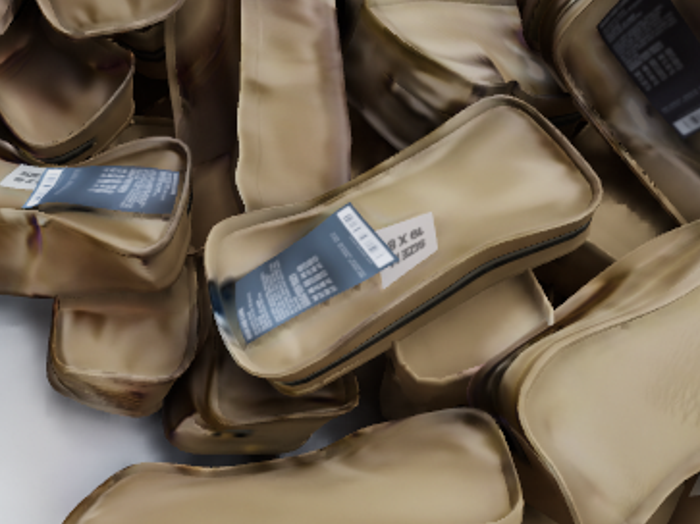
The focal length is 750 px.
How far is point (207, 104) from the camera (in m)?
0.430
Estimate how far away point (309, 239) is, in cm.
35.5
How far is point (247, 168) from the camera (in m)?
0.383
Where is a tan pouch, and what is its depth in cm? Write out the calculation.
Position in the image: (309, 268)
Edge pixels: (220, 332), (569, 142)
Apparent size = √((569 - 220)² + (332 - 142)²) = 397 px
Actual size ≈ 19.0 cm
Distance from the camera = focal length · actual size / apparent size = 750 · 19.0 / 397 = 35.9 cm
